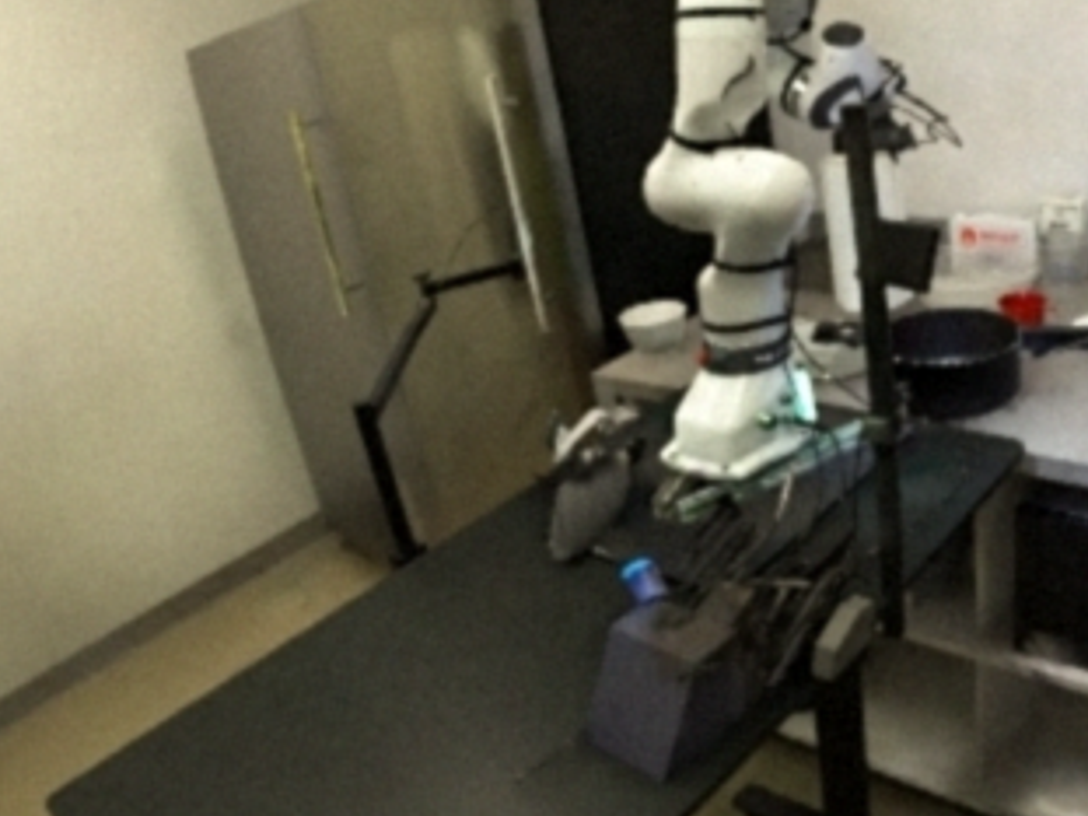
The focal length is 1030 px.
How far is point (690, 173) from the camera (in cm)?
124.2
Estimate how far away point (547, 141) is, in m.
1.902
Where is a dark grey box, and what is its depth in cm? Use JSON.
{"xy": [673, 723], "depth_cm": 90.5}
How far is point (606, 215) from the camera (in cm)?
204.9
